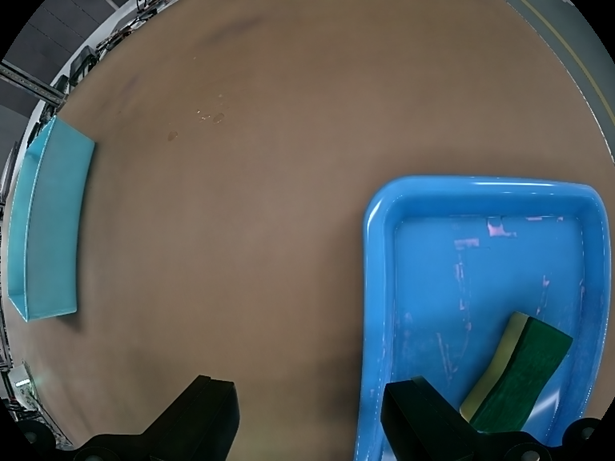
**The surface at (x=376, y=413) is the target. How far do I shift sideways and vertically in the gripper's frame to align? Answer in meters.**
right: 0.048 meters; down: 0.056 meters

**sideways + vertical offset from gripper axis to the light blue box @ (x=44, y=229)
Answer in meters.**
left: 0.393 meters; up: 0.083 meters

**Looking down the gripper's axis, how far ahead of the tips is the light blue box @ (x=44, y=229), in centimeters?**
11.6 centimeters

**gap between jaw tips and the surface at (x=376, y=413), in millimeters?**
94 millimeters

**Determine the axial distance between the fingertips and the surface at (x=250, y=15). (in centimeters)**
13.1 centimeters

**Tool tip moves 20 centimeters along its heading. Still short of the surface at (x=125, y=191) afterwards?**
no

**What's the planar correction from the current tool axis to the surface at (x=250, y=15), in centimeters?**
left: 8.9 centimeters; up: 41.5 centimeters

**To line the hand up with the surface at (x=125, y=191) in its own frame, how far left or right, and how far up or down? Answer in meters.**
left: 0.242 meters; up: 0.137 meters

